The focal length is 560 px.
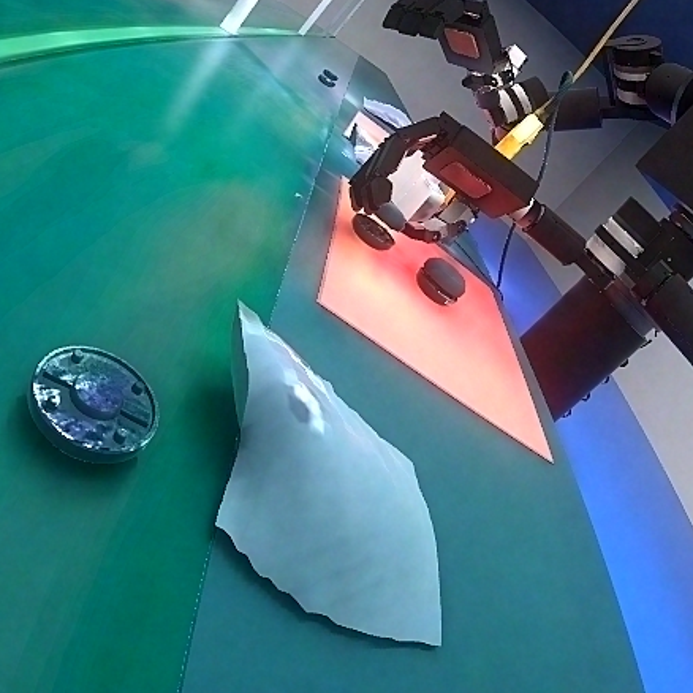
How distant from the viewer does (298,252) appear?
60.1cm

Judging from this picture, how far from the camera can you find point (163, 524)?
0.839 ft

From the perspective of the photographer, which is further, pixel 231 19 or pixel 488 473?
pixel 231 19

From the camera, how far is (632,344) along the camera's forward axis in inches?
35.14

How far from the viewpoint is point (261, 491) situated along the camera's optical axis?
11.10 inches

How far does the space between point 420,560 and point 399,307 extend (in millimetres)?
384

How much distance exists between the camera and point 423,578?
1.048 feet

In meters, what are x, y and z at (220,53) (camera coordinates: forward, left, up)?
(1.211, 0.303, 0.713)

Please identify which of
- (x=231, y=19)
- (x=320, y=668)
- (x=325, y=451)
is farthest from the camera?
(x=231, y=19)

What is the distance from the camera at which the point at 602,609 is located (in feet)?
1.52

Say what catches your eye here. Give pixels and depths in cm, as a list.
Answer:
- pale irregular sheet (284, 494): 28.0 cm

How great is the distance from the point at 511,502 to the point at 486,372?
0.755ft

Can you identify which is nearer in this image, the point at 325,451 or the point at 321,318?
the point at 325,451

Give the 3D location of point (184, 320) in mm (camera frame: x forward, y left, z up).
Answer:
(387, 115, 20)

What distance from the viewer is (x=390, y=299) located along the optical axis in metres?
0.66

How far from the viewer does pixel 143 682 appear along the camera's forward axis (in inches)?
7.42

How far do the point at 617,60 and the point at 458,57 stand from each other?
1.497ft

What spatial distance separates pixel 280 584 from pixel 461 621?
146 mm
